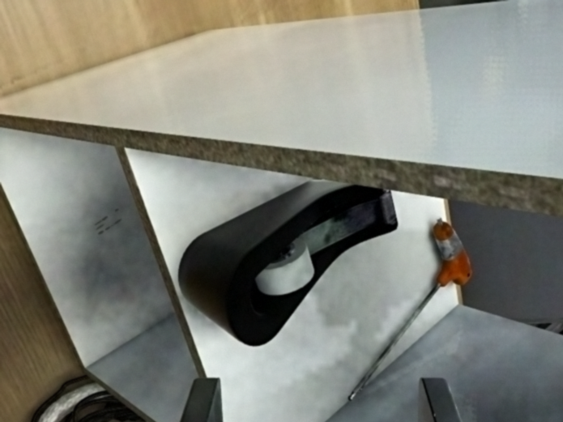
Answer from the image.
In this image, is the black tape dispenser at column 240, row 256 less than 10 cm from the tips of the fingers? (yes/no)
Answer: No
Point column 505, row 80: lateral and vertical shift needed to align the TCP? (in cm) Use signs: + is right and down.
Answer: [8, -7]
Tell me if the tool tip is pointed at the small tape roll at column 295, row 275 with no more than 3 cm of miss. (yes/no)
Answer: No
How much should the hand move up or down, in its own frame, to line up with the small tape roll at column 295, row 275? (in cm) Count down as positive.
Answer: 6
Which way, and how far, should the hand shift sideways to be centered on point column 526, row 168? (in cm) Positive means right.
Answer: 6
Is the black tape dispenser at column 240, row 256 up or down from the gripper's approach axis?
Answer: down
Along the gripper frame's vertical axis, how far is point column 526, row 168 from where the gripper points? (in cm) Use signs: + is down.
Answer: -5
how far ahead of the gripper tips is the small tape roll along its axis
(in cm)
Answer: 23
